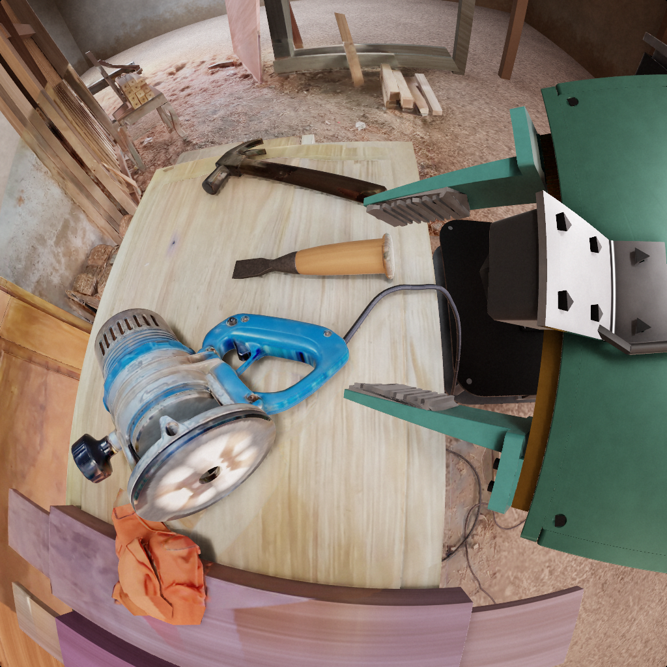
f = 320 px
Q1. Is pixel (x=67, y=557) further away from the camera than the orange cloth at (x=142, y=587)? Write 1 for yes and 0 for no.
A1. 1

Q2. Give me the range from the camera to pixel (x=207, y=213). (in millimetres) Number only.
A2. 441

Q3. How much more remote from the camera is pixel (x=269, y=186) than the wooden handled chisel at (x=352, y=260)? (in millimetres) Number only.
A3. 108

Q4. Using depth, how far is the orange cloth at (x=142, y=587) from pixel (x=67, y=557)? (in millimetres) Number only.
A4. 152

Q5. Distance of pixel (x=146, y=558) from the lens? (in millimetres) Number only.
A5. 209

